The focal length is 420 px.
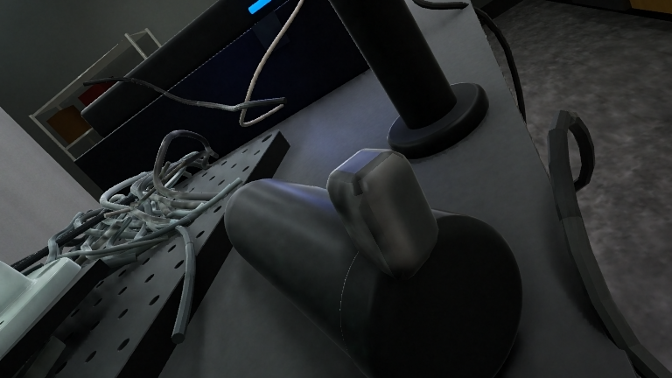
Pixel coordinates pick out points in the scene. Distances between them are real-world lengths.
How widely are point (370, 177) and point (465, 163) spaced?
0.109 metres

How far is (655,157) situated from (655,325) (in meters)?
0.689

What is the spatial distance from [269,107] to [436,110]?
28.1 cm

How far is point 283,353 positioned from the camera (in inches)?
5.58

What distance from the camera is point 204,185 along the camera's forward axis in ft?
1.139

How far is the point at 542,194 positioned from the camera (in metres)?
0.129

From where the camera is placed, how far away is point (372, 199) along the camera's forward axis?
6.9 centimetres

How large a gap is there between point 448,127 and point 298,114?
0.884 feet

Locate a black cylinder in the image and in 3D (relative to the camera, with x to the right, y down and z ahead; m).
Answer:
(399,302), at (0.011, 0.020, 0.075)

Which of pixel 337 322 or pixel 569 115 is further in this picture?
pixel 569 115

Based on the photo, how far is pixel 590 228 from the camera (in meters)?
1.365

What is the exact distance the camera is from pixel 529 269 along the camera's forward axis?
0.360ft

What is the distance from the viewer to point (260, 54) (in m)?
0.413

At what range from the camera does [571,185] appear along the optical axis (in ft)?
0.320

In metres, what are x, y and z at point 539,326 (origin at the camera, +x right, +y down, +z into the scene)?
(0.046, 0.031, 0.096)

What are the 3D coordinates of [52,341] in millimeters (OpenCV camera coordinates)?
(-148, 80, 219)

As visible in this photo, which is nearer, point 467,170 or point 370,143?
point 467,170

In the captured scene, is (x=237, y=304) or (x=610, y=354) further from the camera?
(x=237, y=304)
